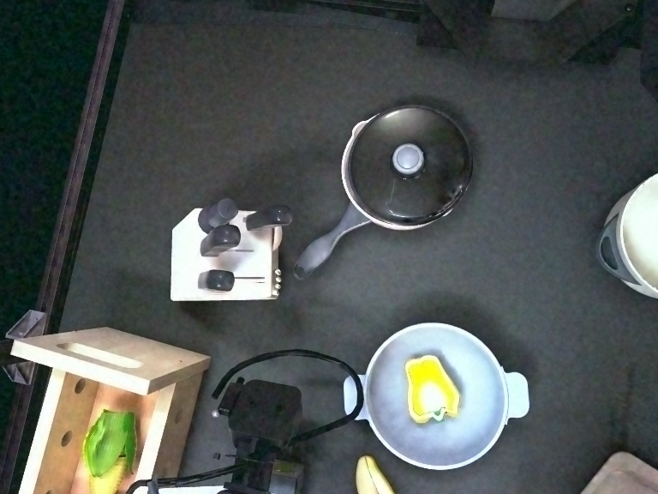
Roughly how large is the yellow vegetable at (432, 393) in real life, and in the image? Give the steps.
Real span: about 5.8 cm
Opposite edges: (430, 355), (435, 420)
Span in the image = sqrt((435 - 430)^2 + (420 - 355)^2) = 65 px
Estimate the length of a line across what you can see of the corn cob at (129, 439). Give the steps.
Real span: about 6.0 cm
Opposite edges: (128, 412), (132, 475)
Span in the image = sqrt((132 - 128)^2 + (475 - 412)^2) = 63 px
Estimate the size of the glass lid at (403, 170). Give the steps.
Real span: about 11.6 cm
Opposite edges: (365, 209), (454, 121)
Span in the image = sqrt((454 - 365)^2 + (209 - 121)^2) = 125 px
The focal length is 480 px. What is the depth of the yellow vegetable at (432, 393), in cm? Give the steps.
Depth = focal length * real span / span in the image = 480 * 5.8 / 65 = 42.8 cm
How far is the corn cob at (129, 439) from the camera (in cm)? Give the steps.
Depth = focal length * real span / span in the image = 480 * 6.0 / 63 = 45.7 cm
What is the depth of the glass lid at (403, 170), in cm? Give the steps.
Depth = focal length * real span / span in the image = 480 * 11.6 / 125 = 44.5 cm
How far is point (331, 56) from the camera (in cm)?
51.0
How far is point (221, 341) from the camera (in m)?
0.494
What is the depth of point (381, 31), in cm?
50.6
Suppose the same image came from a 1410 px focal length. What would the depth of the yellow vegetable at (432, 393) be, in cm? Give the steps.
Depth = focal length * real span / span in the image = 1410 * 5.8 / 65 = 125.8 cm
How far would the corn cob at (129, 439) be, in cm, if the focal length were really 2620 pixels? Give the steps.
Depth = focal length * real span / span in the image = 2620 * 6.0 / 63 = 249.5 cm
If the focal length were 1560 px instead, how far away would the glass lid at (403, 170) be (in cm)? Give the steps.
Depth = focal length * real span / span in the image = 1560 * 11.6 / 125 = 144.8 cm
